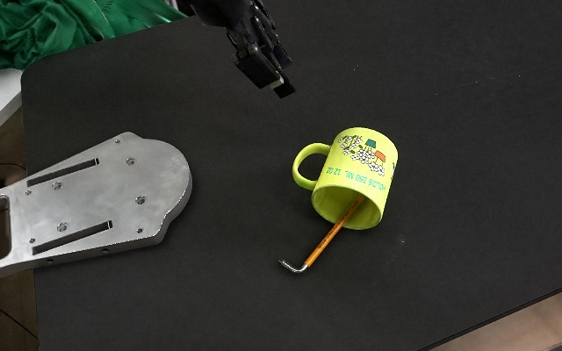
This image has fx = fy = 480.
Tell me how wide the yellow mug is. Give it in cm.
Around 12.0 cm.
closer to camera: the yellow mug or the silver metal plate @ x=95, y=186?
The yellow mug.
